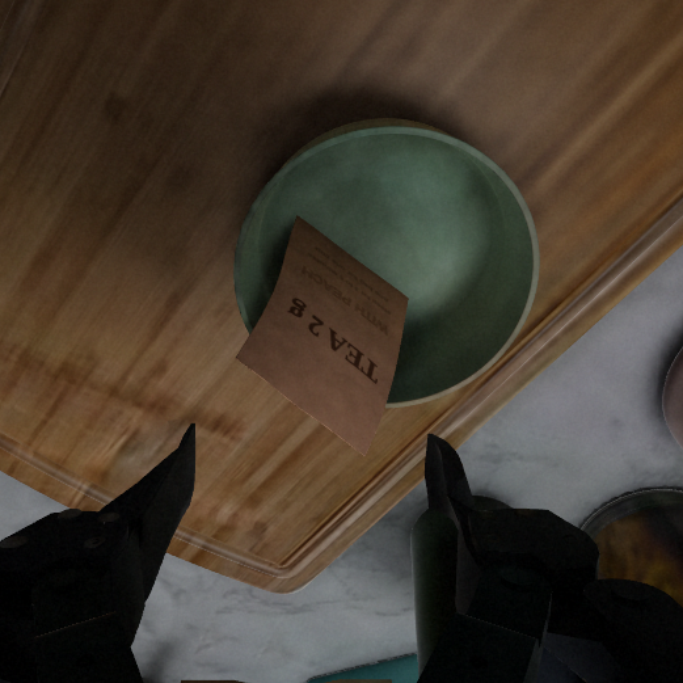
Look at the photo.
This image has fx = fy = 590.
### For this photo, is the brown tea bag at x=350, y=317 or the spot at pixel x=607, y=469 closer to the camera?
the brown tea bag at x=350, y=317

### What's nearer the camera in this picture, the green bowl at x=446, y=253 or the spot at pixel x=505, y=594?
the spot at pixel x=505, y=594

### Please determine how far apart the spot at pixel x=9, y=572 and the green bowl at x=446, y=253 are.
20.9 centimetres

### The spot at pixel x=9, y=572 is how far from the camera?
10.9 centimetres

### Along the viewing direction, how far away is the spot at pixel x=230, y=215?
26.1 centimetres

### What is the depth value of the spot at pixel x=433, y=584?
32.7 centimetres

